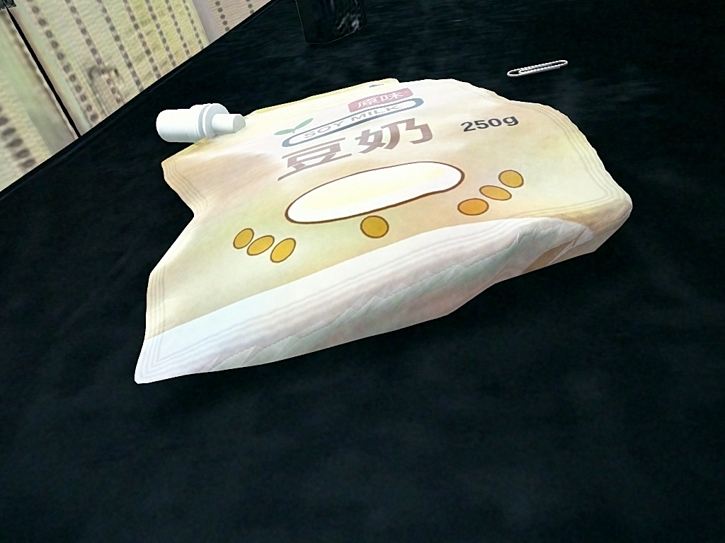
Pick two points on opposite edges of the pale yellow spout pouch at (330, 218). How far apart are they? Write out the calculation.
True span ≈ 12.5 cm
Opposite edges: (172, 244), (608, 173)
Span in pixels = √((608 − 172)² + (244 − 173)²) = 442 px
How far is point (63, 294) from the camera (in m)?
0.176
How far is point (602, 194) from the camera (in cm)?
12.8
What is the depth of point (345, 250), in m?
0.121
